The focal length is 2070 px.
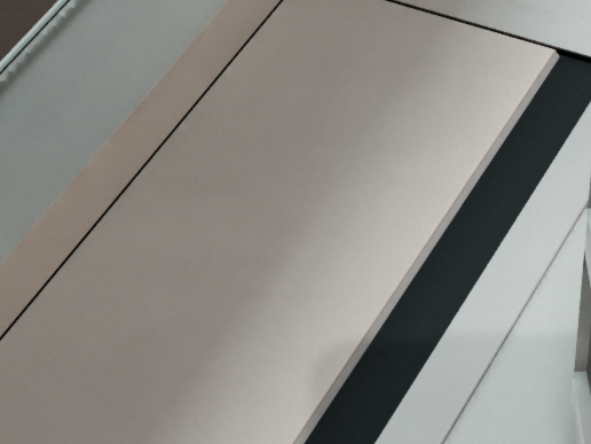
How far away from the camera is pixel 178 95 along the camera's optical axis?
539 millimetres

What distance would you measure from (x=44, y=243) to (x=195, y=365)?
0.183ft

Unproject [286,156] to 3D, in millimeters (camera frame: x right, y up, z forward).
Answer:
(-2, 16, 520)

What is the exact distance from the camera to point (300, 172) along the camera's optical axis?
516 millimetres

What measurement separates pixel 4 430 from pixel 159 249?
64 mm

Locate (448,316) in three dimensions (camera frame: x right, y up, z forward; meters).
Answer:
(0.036, -0.022, 0.482)

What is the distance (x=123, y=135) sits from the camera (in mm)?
528

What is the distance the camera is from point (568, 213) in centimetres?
50.2

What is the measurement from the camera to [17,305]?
0.486 metres

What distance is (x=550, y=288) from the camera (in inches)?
19.15

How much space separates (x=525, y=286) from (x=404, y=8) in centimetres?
10.8

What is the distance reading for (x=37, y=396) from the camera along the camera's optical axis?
46.5 cm

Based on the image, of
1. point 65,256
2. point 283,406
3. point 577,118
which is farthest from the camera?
point 577,118

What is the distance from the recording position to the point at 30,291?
48.9cm

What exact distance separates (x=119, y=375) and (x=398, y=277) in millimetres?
70

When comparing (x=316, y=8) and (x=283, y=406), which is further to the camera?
(x=316, y=8)

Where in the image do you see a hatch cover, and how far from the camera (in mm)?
(285, 209), 506 mm

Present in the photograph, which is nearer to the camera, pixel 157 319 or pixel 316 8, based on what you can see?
pixel 157 319
